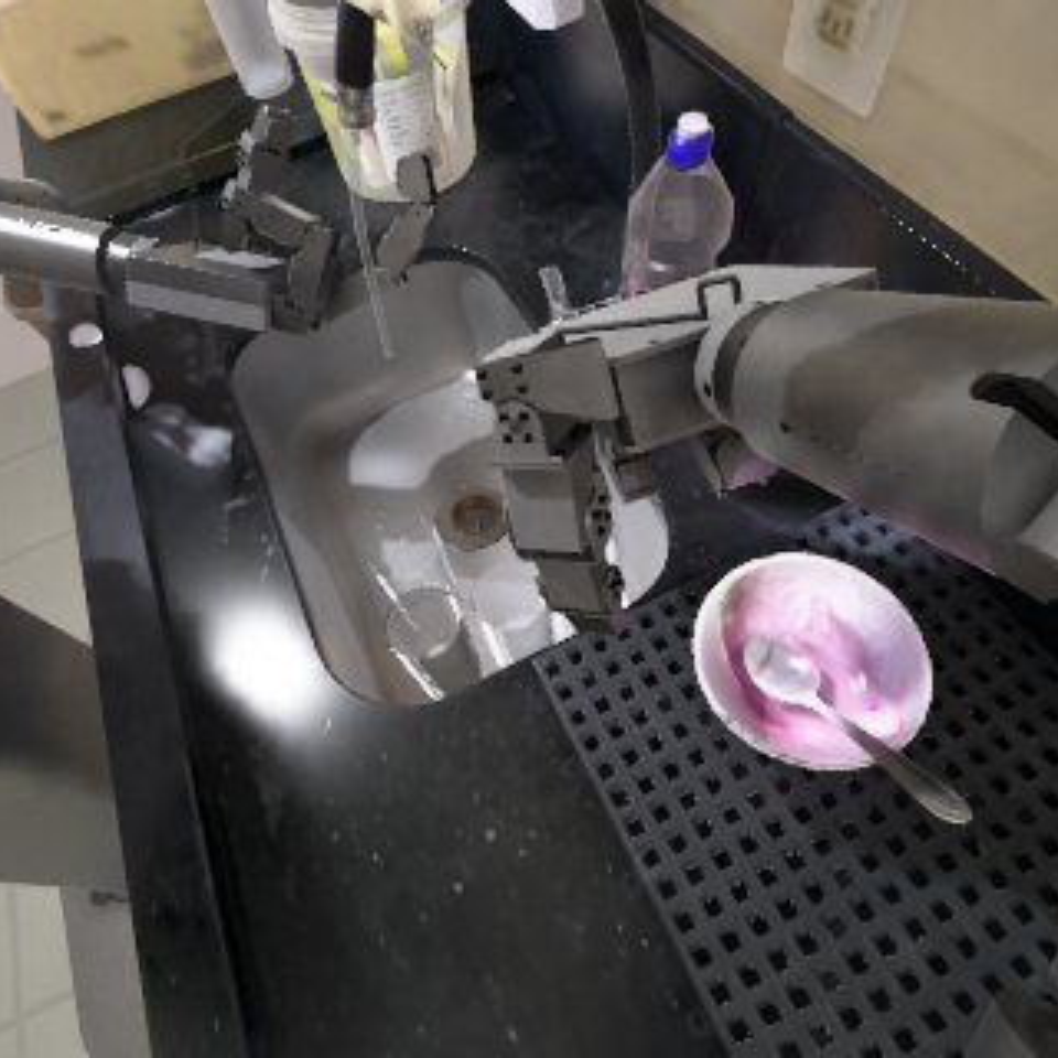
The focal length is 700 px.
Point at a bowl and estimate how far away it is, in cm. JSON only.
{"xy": [834, 616], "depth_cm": 44.0}
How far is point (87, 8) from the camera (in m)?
0.808
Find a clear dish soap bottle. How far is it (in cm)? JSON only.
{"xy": [679, 219], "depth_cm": 41.6}
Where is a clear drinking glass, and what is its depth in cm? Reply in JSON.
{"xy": [405, 553], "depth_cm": 64.7}
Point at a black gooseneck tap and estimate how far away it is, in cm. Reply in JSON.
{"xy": [619, 11], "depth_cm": 38.1}
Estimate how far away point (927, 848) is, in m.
0.390
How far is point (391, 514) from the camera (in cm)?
75.9
